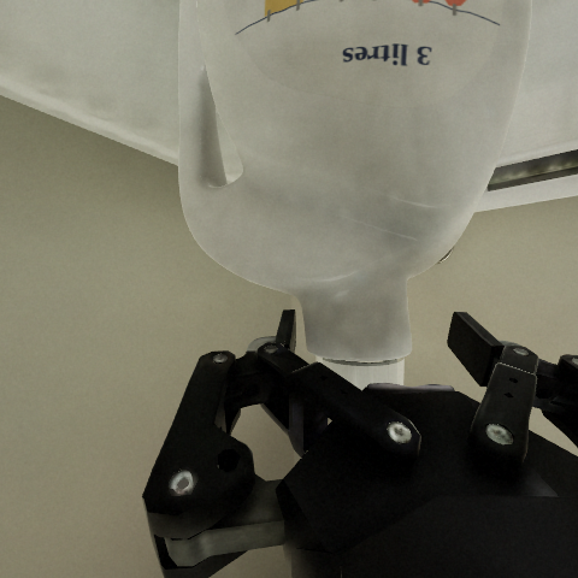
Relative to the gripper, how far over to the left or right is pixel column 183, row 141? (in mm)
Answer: 109 mm left to line up with pixel column 183, row 141.
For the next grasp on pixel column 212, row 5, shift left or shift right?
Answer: My answer: left.
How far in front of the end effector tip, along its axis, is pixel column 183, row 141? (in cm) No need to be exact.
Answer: Still 4 cm.
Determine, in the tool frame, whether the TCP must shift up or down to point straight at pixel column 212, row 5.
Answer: Shift up.
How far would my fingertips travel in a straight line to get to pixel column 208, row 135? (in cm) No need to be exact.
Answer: 15 cm.
